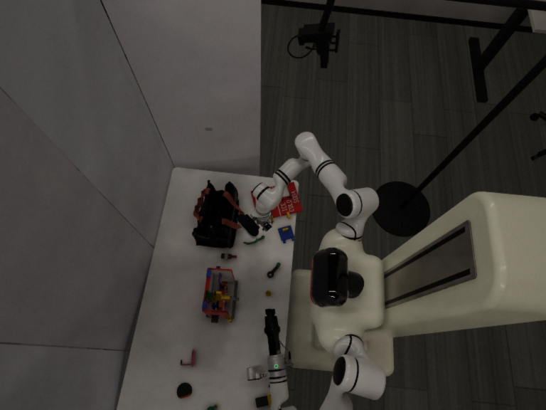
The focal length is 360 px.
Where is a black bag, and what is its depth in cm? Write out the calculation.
Position in the image: (211, 233)
Opposite edges: (216, 247), (220, 190)
Apparent span = √((220 − 216)² + (247 − 190)²) = 57 px
Actual span ≈ 24.7 cm
Depth = focal length × actual span / apparent span = 360 × 24.7 / 57 = 156.0 cm
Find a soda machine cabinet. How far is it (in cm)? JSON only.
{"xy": [230, 313], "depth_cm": 144.9}
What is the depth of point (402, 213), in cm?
242.5
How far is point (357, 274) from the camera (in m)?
0.991
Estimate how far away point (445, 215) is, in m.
0.733
